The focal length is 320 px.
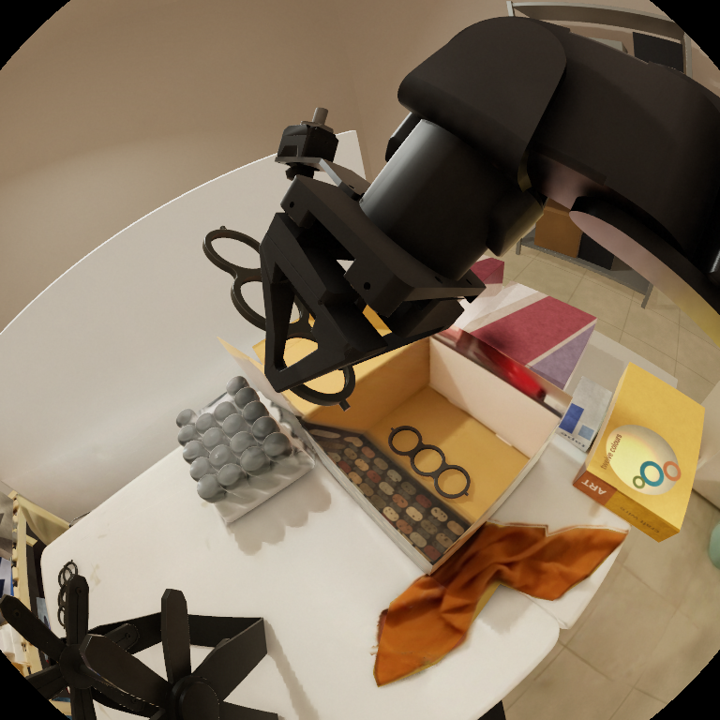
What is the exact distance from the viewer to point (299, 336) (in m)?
0.196

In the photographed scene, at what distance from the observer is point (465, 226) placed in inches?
4.04

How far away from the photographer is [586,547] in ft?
1.047

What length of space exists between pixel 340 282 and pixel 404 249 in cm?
2.6

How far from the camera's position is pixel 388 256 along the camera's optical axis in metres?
0.095

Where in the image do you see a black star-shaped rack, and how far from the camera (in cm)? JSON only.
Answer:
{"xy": [225, 637], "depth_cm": 31.3}

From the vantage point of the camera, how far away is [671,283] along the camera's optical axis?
7.1cm

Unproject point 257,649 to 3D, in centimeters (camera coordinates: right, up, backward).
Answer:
(-13.2, -37.2, -27.5)

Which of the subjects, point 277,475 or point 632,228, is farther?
point 277,475

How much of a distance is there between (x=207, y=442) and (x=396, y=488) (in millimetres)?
313

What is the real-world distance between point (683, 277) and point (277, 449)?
47.2cm

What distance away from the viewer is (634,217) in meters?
0.067

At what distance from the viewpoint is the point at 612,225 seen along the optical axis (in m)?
0.071

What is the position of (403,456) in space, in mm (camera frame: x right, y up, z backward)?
(70, -154, -493)

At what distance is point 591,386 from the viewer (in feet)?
1.590

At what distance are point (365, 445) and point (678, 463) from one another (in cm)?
53.9

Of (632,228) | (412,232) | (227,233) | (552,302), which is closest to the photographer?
(632,228)

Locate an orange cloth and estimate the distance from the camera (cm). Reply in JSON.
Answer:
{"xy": [571, 554], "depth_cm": 31.1}

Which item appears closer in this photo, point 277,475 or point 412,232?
point 412,232
